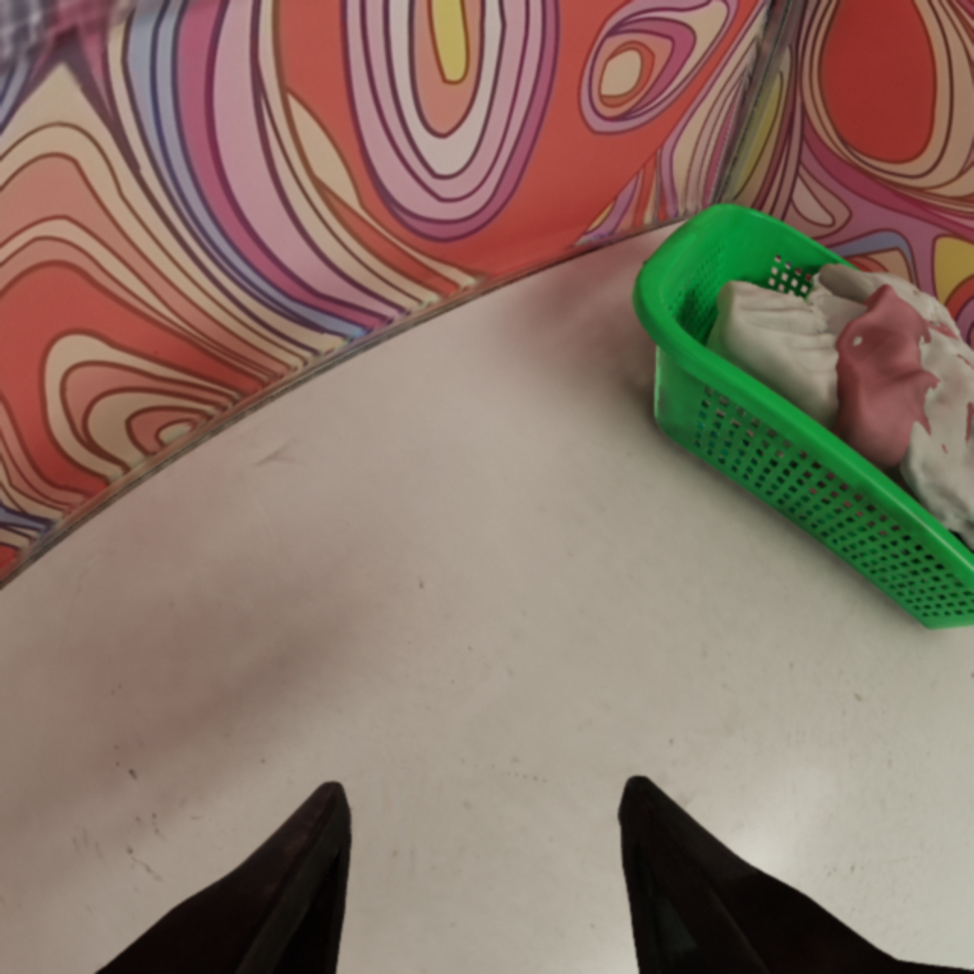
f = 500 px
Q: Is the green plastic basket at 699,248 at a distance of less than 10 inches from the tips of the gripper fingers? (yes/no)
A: no
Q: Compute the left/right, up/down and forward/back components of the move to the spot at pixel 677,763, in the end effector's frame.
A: 4.0 inches to the right, 4.3 inches down and 3.9 inches forward
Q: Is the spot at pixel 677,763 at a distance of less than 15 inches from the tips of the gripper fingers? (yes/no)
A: yes
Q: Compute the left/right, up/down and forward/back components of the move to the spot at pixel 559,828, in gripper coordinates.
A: 1.4 inches to the right, 4.9 inches down and 3.0 inches forward
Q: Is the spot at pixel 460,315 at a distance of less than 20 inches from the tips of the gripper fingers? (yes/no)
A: yes
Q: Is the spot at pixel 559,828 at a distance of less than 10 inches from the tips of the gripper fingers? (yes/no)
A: yes
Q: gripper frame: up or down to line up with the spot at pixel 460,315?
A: up
